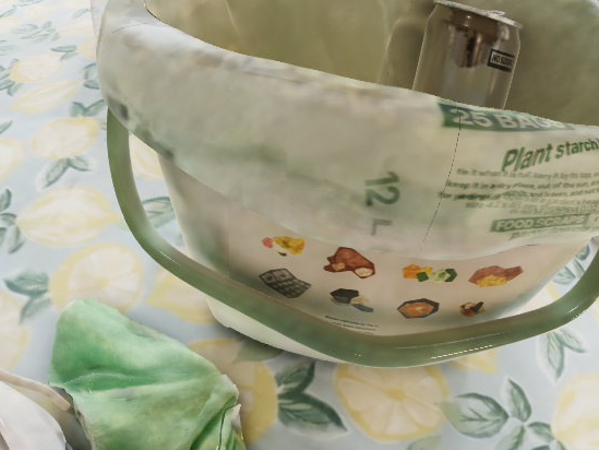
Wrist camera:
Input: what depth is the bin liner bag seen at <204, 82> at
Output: From the look of it, the bin liner bag seen at <204, 82> is 161 mm from the camera.
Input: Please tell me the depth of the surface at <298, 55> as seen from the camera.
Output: Seen from the camera, the surface at <298, 55> lies at a depth of 317 mm.
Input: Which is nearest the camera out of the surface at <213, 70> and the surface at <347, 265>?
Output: Between the surface at <213, 70> and the surface at <347, 265>, the one that comes first in depth is the surface at <213, 70>.
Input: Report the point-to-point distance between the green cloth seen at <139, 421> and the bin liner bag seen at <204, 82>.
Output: In the real scene, the green cloth seen at <139, 421> and the bin liner bag seen at <204, 82> are separated by 161 mm, point to point.
